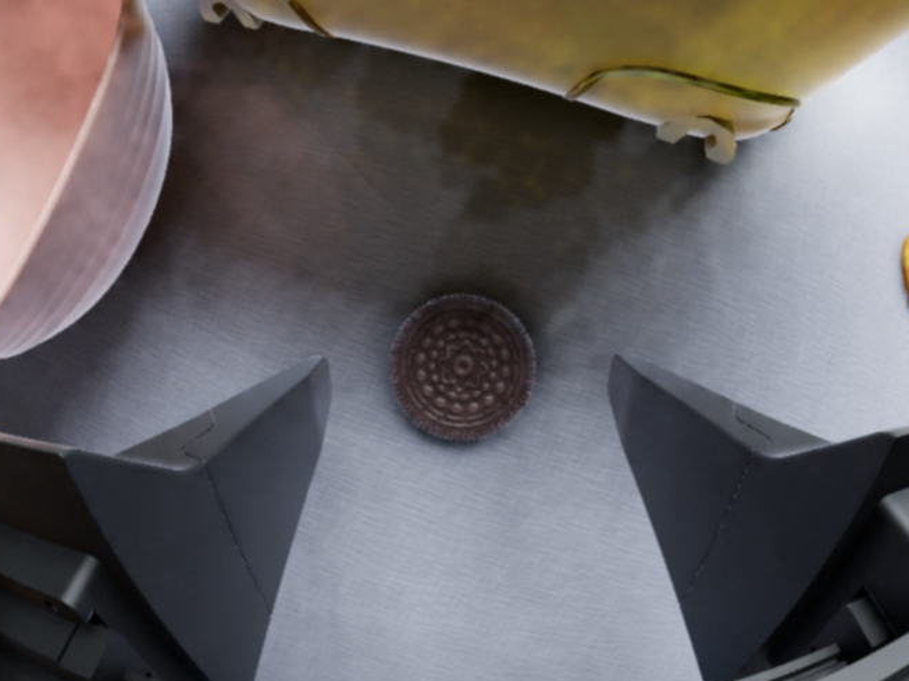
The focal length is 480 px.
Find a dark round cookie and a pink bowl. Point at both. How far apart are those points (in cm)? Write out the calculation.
Dark round cookie: at (470, 382), depth ≈ 13.7 cm
Pink bowl: at (36, 174), depth ≈ 14.7 cm
Difference in the image plane ≈ 20.7 cm
Depth difference = 14.7 - 13.7 = 1.0 cm
Straight-line distance = √(difference in the image plane² + depth difference²) = √(20.7² + 1.0²) = 20.7 cm
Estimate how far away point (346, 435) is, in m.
0.145
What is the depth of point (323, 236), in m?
0.152
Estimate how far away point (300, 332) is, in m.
0.148
